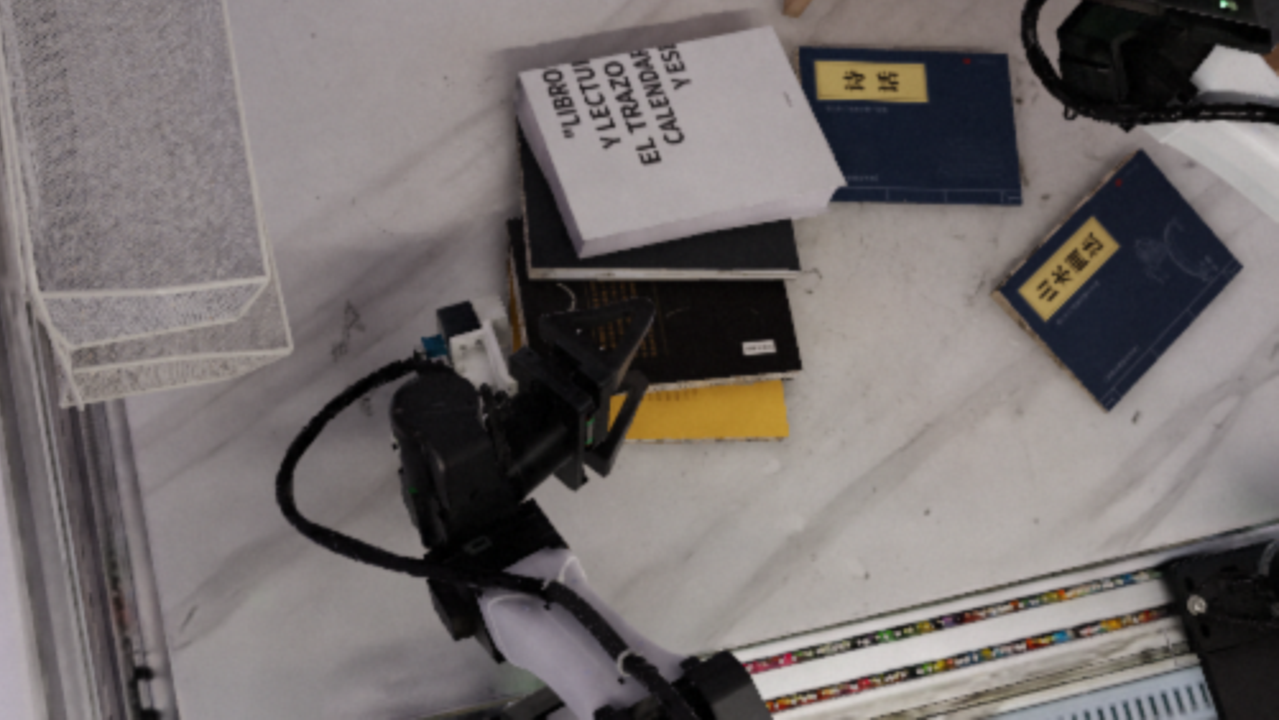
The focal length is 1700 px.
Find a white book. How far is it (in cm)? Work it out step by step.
Location: (626, 172)
Opposite edges: (541, 167), (814, 116)
Size in pixels = sqrt((814 - 541)**2 + (167 - 116)**2) = 278 px
True size ~ 21.8 cm
Distance from the camera = focal length * true size / size in pixels = 1700 * 21.8 / 278 = 133.3 cm
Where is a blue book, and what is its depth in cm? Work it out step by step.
Location: (1104, 274)
Opposite edges: (1062, 219), (1179, 336)
Size in pixels = sqrt((1179 - 1062)**2 + (336 - 219)**2) = 165 px
True size ~ 13.4 cm
Distance from the camera = focal length * true size / size in pixels = 1700 * 13.4 / 165 = 138.1 cm
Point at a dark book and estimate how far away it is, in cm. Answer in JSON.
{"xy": [736, 248], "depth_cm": 130.2}
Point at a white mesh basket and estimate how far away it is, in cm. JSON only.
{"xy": [42, 307], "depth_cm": 86.6}
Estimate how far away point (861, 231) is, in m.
1.371
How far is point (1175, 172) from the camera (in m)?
1.426
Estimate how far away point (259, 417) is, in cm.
126.0
